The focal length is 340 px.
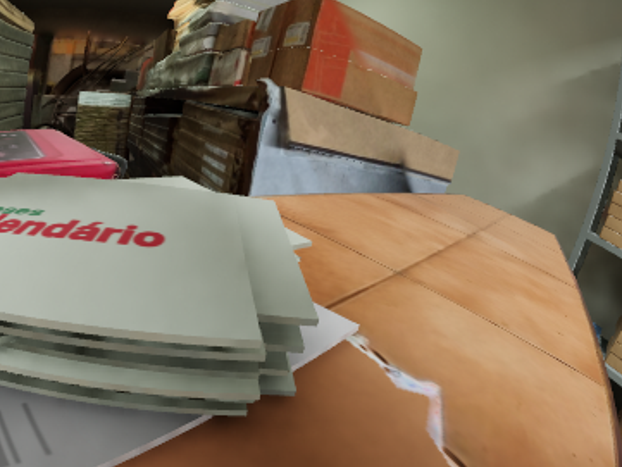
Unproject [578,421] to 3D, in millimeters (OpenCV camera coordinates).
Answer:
(157, 101, 131)

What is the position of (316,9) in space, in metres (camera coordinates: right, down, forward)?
(0.020, -0.515, 0.665)

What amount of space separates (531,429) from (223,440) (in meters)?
0.146

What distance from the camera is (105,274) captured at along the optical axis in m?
0.093

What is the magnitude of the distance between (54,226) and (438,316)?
0.230m

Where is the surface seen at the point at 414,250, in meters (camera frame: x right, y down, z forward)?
(0.109, 0.017, 0.348)

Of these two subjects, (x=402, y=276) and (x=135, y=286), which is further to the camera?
(x=402, y=276)

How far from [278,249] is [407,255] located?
0.671 ft

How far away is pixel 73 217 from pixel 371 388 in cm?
15.4

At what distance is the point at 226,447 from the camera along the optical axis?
3.64 inches

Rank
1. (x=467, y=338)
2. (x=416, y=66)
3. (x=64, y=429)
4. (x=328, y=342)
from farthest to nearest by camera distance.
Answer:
(x=416, y=66)
(x=467, y=338)
(x=328, y=342)
(x=64, y=429)

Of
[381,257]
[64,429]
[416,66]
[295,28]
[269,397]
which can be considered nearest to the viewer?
[64,429]

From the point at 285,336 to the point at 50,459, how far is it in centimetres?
8.8

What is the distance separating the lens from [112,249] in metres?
0.109

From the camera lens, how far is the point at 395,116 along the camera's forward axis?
902mm

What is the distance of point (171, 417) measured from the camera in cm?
9.3

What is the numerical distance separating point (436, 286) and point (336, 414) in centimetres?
17.9

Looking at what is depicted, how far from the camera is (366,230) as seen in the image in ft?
1.233

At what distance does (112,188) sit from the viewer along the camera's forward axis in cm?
17.5

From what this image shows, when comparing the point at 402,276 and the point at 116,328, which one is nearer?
the point at 116,328

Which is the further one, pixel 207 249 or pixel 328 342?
pixel 328 342

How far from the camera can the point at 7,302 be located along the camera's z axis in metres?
0.065

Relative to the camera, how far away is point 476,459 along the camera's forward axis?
10.4 centimetres
